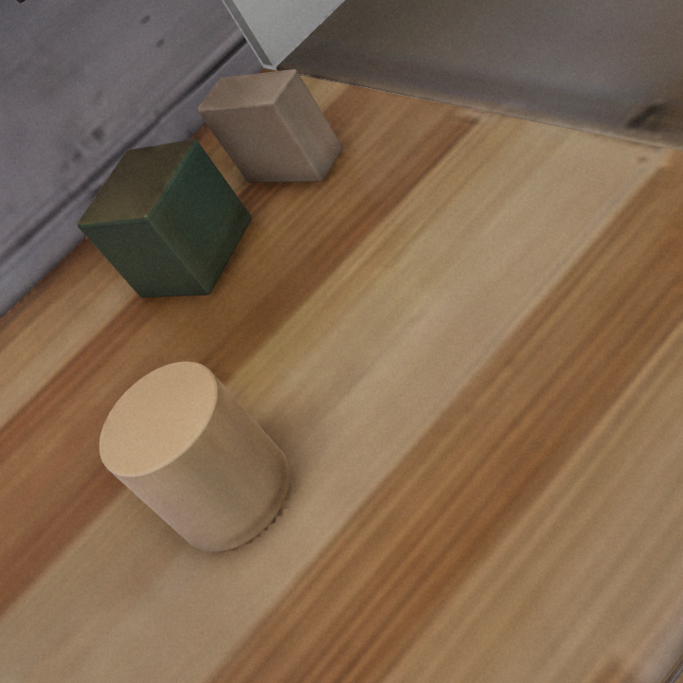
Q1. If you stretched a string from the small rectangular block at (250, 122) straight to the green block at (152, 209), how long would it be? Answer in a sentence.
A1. The small rectangular block at (250, 122) and the green block at (152, 209) sit about 1.6 inches from each other.

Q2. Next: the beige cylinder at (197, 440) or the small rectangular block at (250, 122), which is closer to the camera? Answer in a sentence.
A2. In the depth comparison of the beige cylinder at (197, 440) and the small rectangular block at (250, 122), the closer one is the beige cylinder.

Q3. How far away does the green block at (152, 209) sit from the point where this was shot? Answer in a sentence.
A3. Measured from the camera, the green block at (152, 209) is 10.0 inches away.

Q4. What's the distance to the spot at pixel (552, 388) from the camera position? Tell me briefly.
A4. The spot at pixel (552, 388) sits 7.8 inches from the camera.

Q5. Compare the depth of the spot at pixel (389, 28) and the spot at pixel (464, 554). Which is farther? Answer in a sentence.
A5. Of the spot at pixel (389, 28) and the spot at pixel (464, 554), the one sitting further away is the spot at pixel (389, 28).

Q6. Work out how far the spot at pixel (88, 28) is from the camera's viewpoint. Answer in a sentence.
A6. The spot at pixel (88, 28) lies at roughly 12.0 inches from the camera.

